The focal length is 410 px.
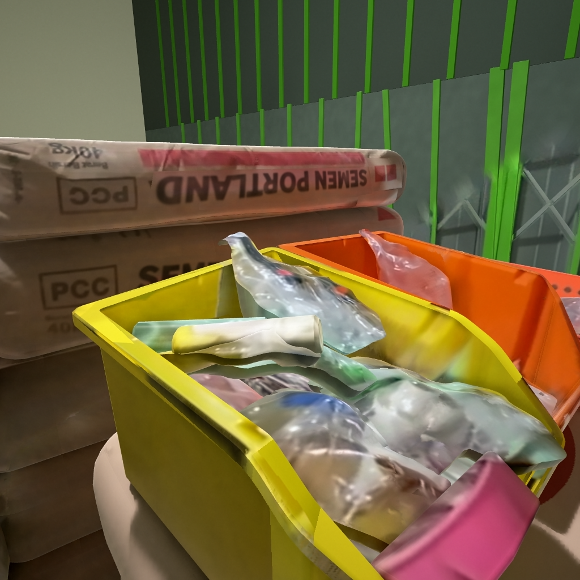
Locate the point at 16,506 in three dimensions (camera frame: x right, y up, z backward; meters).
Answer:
(-0.258, -0.204, -0.385)

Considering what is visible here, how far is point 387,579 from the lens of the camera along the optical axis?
0.125 metres

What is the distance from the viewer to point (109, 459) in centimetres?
31.3

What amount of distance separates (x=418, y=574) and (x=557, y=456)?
91mm

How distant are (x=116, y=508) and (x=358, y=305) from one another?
0.707 feet

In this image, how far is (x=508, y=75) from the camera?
1.342 meters

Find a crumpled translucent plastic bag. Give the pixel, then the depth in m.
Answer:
(261, 281), 0.272 m

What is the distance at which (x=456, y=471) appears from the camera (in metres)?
0.204

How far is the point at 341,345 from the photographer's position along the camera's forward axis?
0.762ft

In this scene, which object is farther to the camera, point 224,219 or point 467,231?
point 467,231

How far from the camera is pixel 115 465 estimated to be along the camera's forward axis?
30.4 cm

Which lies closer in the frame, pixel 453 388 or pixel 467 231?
pixel 453 388

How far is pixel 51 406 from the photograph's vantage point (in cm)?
38.1

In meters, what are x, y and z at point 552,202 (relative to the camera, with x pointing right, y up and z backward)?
(0.828, 0.276, -1.287)

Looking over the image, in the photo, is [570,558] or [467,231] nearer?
[570,558]

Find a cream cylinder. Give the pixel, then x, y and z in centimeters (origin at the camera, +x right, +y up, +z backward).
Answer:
(237, 339), at (-2.6, -2.4, -20.1)

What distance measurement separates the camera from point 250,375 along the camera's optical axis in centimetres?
23.4

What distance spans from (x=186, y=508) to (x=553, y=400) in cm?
30.2

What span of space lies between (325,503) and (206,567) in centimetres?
10.7
